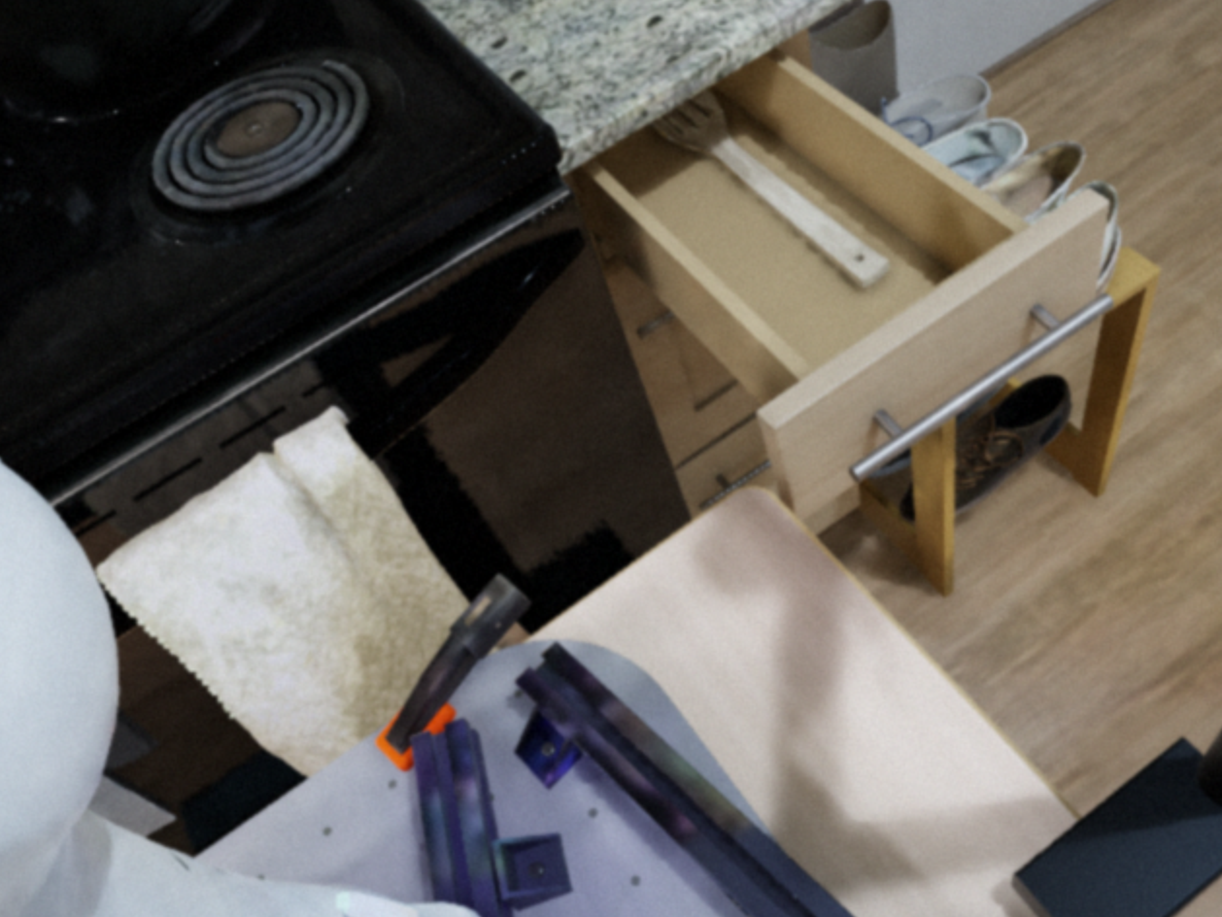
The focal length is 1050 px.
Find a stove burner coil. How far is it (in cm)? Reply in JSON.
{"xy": [271, 133], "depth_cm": 68.3}
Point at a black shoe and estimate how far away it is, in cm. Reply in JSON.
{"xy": [1022, 420], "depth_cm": 139.2}
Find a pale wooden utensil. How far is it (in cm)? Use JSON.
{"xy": [737, 160], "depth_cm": 84.3}
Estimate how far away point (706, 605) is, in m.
0.59
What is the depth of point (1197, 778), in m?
0.46
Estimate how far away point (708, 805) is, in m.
0.49
